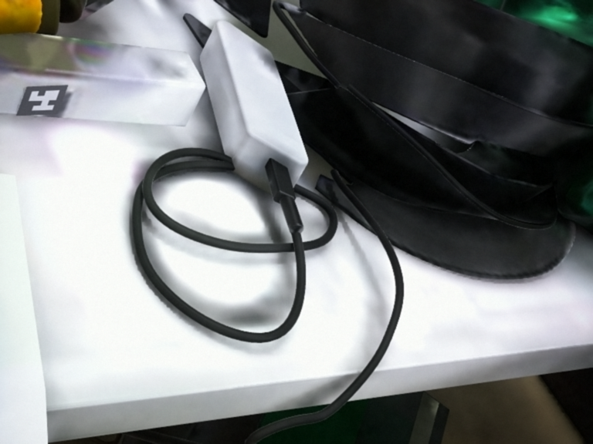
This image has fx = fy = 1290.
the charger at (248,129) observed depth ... 63 cm.
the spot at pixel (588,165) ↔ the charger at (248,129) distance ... 19 cm.
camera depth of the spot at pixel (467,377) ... 63 cm.
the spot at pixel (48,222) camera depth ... 56 cm.
